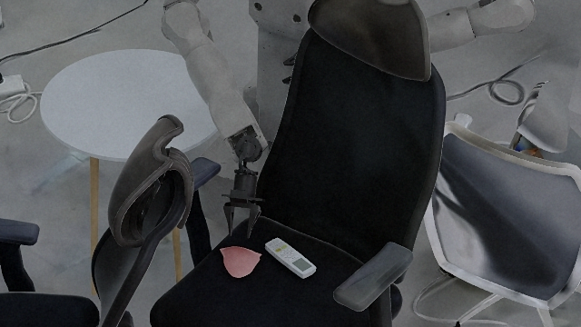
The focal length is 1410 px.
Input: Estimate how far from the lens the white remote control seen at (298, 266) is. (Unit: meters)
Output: 3.55 meters
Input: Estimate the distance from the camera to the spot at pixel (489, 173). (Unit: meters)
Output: 3.54 meters
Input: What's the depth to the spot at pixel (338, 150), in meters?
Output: 3.62 meters
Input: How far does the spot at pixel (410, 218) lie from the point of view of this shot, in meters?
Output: 3.49 meters
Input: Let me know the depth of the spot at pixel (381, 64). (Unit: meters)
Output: 3.39 meters
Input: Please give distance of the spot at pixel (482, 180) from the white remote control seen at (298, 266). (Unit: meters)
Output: 0.51 meters
